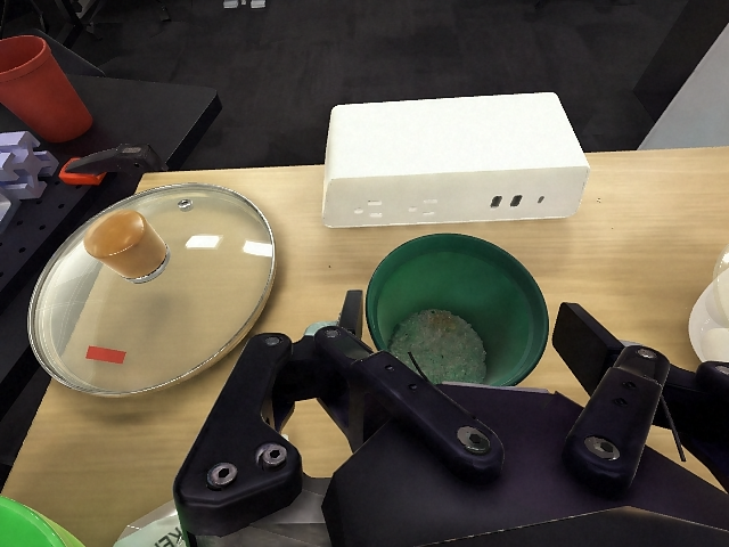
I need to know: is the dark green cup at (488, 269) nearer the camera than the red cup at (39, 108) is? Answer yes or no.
Yes
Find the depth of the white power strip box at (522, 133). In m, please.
Somewhere near 0.235 m.
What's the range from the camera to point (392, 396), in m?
It's about 0.084 m away.
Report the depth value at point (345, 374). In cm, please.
About 10.1 cm from the camera.
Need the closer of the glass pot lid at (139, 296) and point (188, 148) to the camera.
The glass pot lid at (139, 296), I think.
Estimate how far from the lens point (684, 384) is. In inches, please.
4.1 in or so.
